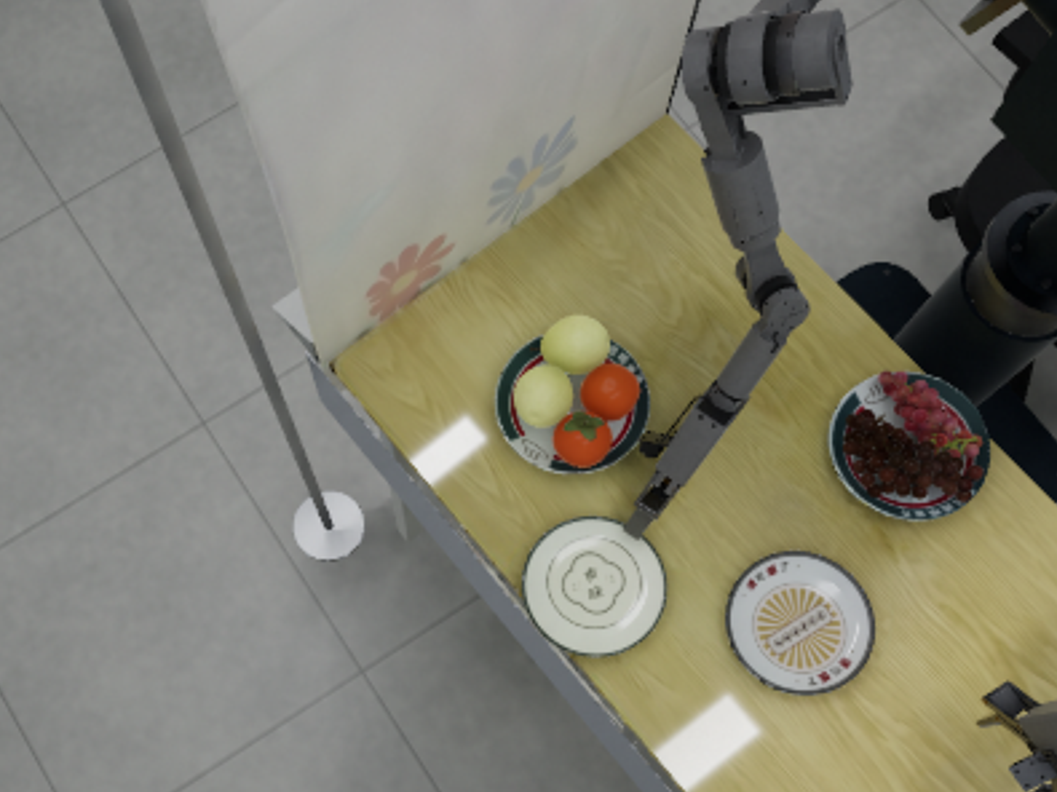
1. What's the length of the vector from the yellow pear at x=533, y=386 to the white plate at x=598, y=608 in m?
0.29 metres
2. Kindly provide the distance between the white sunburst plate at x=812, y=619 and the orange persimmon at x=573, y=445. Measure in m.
0.36 metres
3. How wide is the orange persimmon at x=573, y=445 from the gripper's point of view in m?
0.07 metres
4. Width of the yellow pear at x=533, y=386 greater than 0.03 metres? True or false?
true
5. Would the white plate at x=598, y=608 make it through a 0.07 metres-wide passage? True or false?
false
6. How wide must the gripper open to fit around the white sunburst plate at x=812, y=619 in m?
0.18 metres
